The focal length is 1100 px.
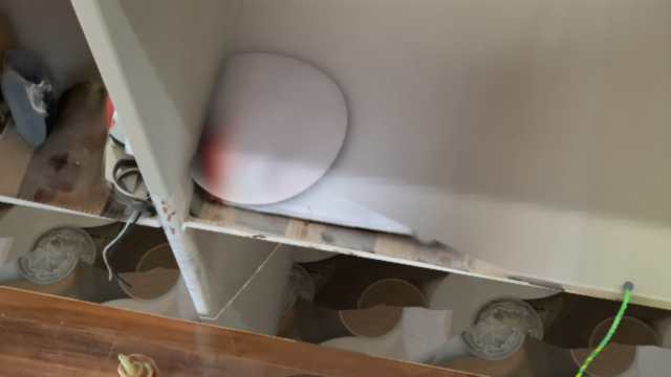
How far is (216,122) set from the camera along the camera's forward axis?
0.928 meters

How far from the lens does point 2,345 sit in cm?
109.5

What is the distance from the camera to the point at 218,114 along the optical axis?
93.1 cm

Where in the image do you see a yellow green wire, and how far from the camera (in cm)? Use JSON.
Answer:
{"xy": [601, 346], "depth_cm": 93.7}

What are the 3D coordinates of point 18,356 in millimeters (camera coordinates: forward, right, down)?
(1090, -313, 166)

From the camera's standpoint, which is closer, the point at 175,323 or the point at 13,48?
the point at 13,48

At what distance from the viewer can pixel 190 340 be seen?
109.1 centimetres

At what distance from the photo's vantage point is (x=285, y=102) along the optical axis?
0.934 metres

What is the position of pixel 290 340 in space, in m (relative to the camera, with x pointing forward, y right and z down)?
(1.088, -0.044, 0.151)

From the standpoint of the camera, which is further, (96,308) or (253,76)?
(96,308)

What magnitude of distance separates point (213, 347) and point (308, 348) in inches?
3.71

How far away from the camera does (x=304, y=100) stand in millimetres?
935

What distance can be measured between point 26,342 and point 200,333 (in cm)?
17.3

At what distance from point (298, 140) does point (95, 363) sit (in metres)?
0.338

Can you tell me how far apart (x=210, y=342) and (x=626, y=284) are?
42.8 cm

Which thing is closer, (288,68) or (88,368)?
(288,68)

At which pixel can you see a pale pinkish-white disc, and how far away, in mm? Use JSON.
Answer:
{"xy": [288, 125], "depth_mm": 925}

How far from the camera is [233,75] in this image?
0.948 meters

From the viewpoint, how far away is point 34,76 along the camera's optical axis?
0.955 meters
